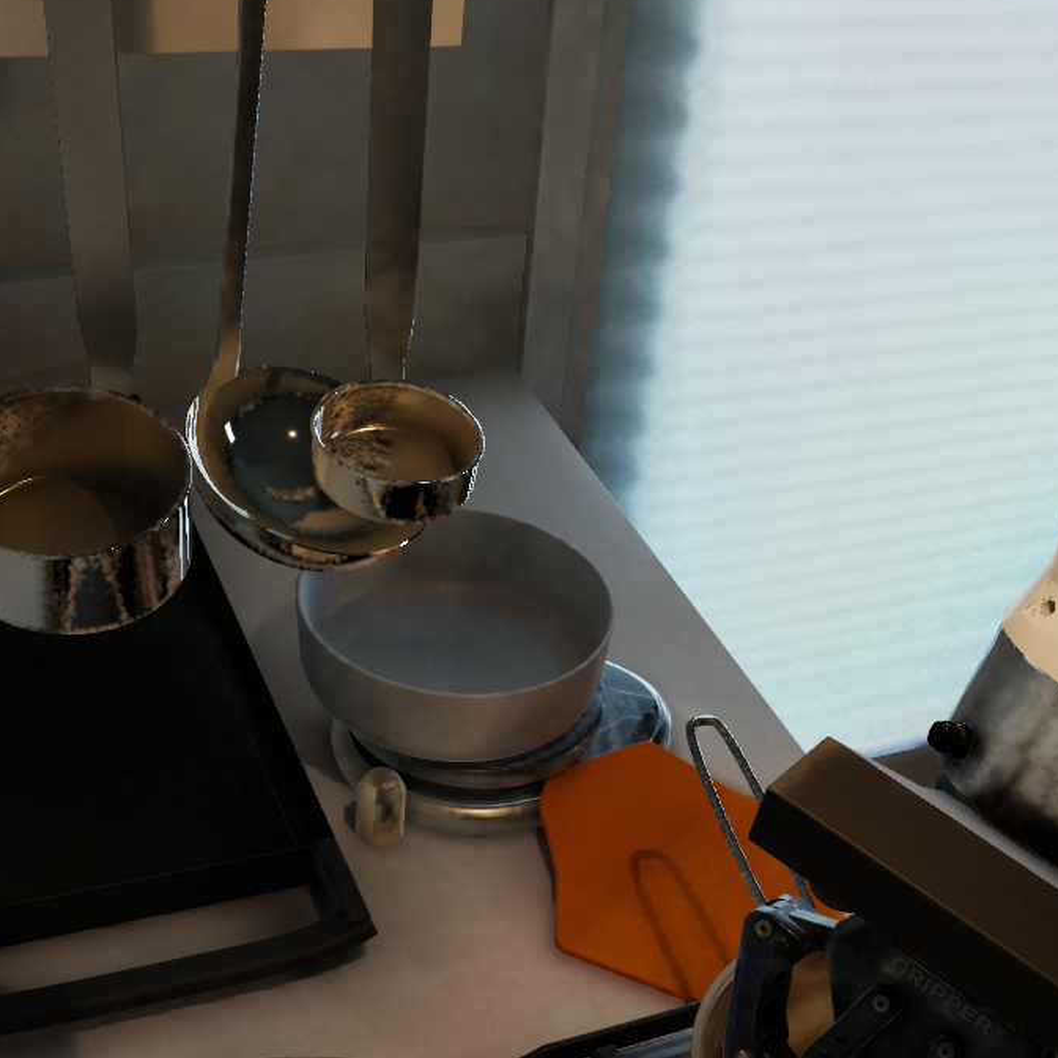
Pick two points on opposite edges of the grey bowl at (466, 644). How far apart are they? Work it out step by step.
True span ≈ 17.9 cm
Opposite edges: (318, 697), (608, 585)
Apparent span = √((608 - 318)² + (697 - 585)²) = 311 px
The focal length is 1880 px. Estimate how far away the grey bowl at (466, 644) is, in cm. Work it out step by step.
Depth = focal length × true span / apparent span = 1880 × 17.9 / 311 = 108.2 cm
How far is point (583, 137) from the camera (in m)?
1.362
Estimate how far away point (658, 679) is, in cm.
119.2
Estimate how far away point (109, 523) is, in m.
0.580
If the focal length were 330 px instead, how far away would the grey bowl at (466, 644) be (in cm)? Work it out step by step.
Depth = focal length × true span / apparent span = 330 × 17.9 / 311 = 19.0 cm
